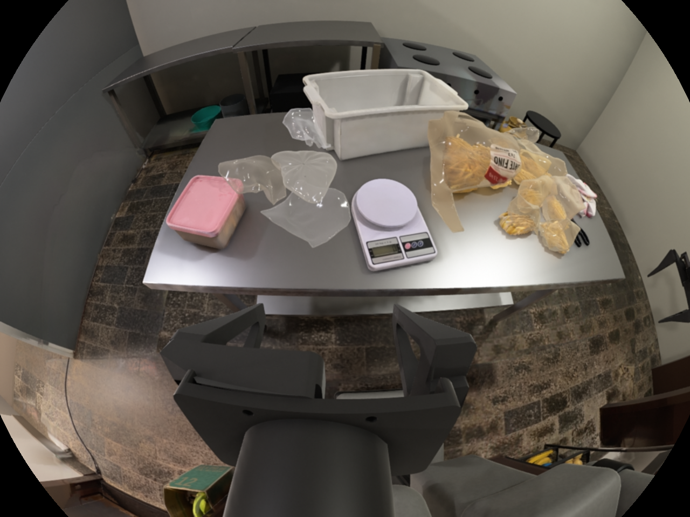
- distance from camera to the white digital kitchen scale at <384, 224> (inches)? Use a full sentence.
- The depth of the white digital kitchen scale at <384, 224> is 21.3 in.
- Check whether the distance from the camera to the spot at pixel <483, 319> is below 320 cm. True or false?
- True.
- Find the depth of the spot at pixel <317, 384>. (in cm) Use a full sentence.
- The spot at pixel <317, 384> lies at roughly 8.2 cm from the camera.
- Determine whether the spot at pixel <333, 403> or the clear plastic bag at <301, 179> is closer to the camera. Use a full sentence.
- Looking at the spot at pixel <333, 403> and the clear plastic bag at <301, 179>, the camera sits closer to the spot at pixel <333, 403>.
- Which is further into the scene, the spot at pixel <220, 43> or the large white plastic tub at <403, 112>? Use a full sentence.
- For the spot at pixel <220, 43> versus the large white plastic tub at <403, 112>, the deeper object is the spot at pixel <220, 43>.
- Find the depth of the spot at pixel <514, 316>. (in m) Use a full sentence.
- Looking through the camera, the spot at pixel <514, 316> is about 1.369 m away.
